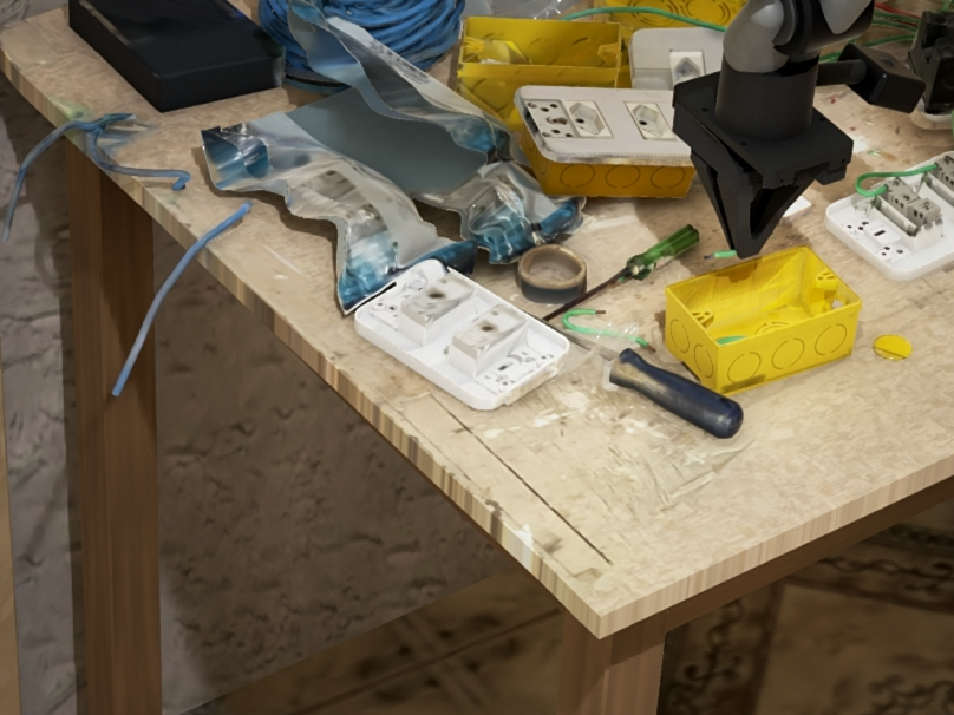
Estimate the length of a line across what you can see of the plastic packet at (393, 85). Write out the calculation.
Physical size ≈ 17.7 cm
Edges: (287, 11), (502, 162)
Apparent size = √((502 - 287)² + (162 - 11)²) = 263 px
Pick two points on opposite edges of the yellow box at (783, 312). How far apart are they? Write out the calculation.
Physical size ≈ 12.1 cm
Edges: (667, 350), (852, 291)
Apparent size = √((852 - 667)² + (350 - 291)²) = 194 px
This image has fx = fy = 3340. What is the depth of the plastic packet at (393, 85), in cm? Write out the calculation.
Distance = focal length · physical size / apparent size = 3340 · 17.7 / 263 = 224.8 cm
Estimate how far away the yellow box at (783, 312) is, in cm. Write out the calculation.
Distance = focal length · physical size / apparent size = 3340 · 12.1 / 194 = 208.3 cm
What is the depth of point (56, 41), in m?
2.30
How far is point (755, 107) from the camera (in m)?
1.95
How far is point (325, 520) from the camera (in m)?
2.83
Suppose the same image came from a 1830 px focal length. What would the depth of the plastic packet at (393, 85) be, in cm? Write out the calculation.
Distance = focal length · physical size / apparent size = 1830 · 17.7 / 263 = 123.2 cm
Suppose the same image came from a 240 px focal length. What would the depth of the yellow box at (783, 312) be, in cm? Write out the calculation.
Distance = focal length · physical size / apparent size = 240 · 12.1 / 194 = 15.0 cm
